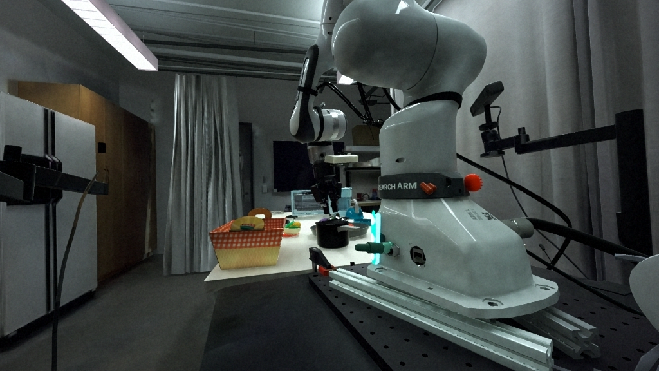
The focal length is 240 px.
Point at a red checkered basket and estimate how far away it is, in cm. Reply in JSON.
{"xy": [228, 254], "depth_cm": 59.1}
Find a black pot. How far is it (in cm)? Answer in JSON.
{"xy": [341, 239], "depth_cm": 76.9}
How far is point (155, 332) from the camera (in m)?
1.672
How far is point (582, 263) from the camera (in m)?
1.028
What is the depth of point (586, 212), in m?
1.028
